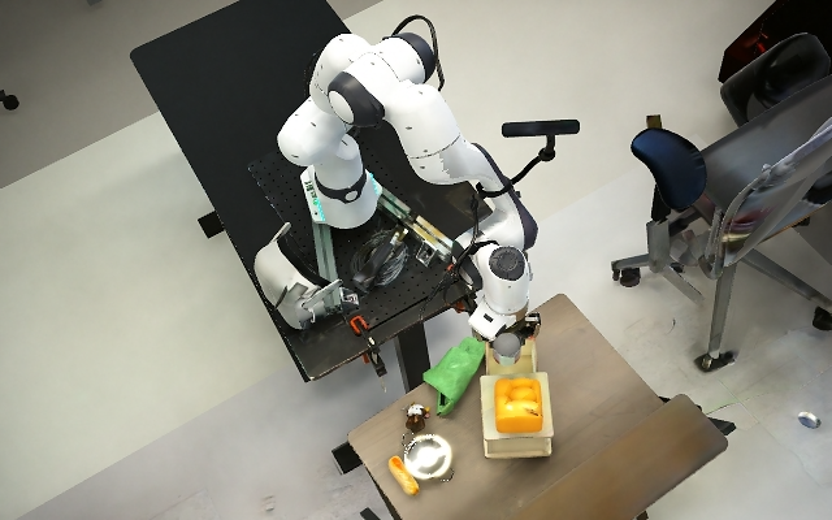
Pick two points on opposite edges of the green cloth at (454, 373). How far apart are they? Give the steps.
Physical size ≈ 8.7 cm
Edge pixels: (438, 362), (467, 383)
Size in the image = √((467 - 438)² + (383 - 362)²) = 36 px
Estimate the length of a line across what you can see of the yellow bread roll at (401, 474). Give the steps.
Physical size ≈ 9.8 cm
Edge pixels: (391, 459), (416, 495)
Size in the image = √((416 - 391)² + (495 - 459)²) = 44 px
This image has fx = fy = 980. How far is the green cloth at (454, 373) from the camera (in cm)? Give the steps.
Distance = focal length · physical size / size in the image = 980 · 8.7 / 36 = 236.8 cm
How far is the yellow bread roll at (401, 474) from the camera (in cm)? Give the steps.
Distance = focal length · physical size / size in the image = 980 · 9.8 / 44 = 218.3 cm
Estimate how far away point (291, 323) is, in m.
2.274
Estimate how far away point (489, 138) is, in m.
3.546
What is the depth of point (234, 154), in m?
2.604
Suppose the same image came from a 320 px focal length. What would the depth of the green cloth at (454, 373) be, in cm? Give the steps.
Distance = focal length · physical size / size in the image = 320 · 8.7 / 36 = 77.3 cm
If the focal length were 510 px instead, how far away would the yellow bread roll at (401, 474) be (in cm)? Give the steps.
Distance = focal length · physical size / size in the image = 510 · 9.8 / 44 = 113.6 cm
